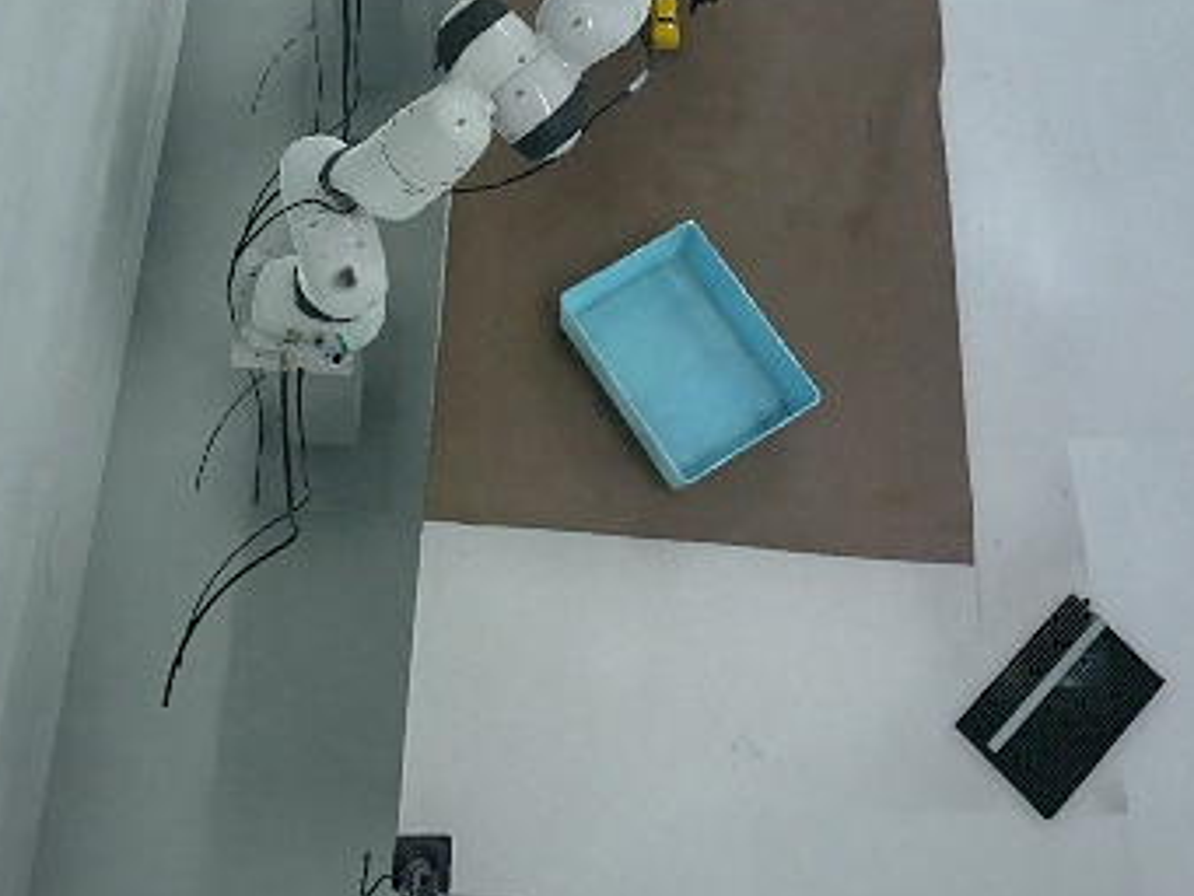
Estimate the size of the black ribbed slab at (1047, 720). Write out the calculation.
Actual size ≈ 25.9 cm
Opposite edges: (1001, 773), (1120, 638)
Size in pixels = √((1120 - 1001)² + (773 - 638)²) = 180 px
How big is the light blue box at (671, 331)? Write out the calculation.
Actual size ≈ 32.7 cm
Opposite edges: (622, 259), (749, 445)
Size in pixels = √((749 - 622)² + (445 - 259)²) = 225 px
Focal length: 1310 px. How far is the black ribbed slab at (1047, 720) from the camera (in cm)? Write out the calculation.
Depth = focal length × actual size / size in pixels = 1310 × 25.9 / 180 = 188.5 cm
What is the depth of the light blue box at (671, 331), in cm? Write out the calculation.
Depth = focal length × actual size / size in pixels = 1310 × 32.7 / 225 = 190.4 cm
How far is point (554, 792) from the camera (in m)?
1.72
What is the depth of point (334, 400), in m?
2.30
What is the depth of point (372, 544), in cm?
256.9
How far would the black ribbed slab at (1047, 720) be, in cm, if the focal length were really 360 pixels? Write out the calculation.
Depth = focal length × actual size / size in pixels = 360 × 25.9 / 180 = 51.8 cm
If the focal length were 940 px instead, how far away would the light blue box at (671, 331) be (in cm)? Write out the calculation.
Depth = focal length × actual size / size in pixels = 940 × 32.7 / 225 = 136.6 cm
